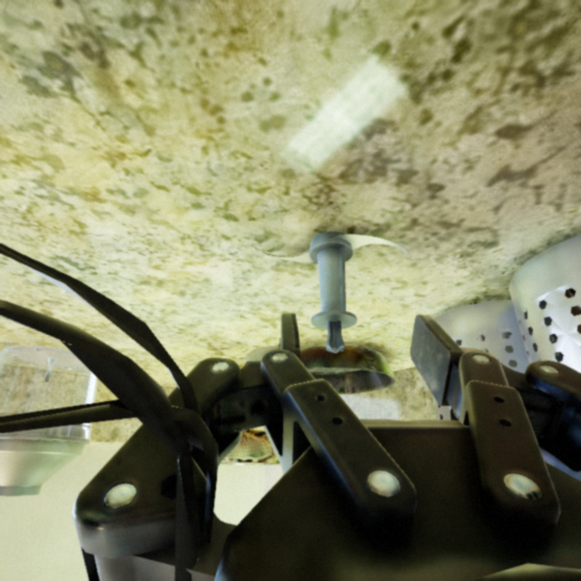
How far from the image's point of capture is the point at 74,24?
0.13 meters

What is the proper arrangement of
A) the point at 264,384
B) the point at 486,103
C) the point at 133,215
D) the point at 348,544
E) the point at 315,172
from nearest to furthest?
the point at 348,544 → the point at 264,384 → the point at 486,103 → the point at 315,172 → the point at 133,215

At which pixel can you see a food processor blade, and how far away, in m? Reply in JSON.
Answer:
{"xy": [331, 259], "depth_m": 0.229}

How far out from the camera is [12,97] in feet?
0.50

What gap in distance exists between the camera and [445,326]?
338mm

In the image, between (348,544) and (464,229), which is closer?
(348,544)

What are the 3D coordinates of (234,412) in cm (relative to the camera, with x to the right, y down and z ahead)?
(-1.7, 3.7, 11.2)

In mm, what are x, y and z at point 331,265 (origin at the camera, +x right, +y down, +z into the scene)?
(25, -15, 227)

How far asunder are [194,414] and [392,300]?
28.4 centimetres

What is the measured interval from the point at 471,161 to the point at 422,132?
0.110 ft

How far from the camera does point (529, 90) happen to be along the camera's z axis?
0.479 ft

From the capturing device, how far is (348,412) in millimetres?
85

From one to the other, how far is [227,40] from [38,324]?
4.81 inches

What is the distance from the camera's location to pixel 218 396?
103mm

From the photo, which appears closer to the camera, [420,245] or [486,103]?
[486,103]

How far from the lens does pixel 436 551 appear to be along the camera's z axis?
0.06 m

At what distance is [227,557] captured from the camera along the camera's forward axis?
0.06 metres
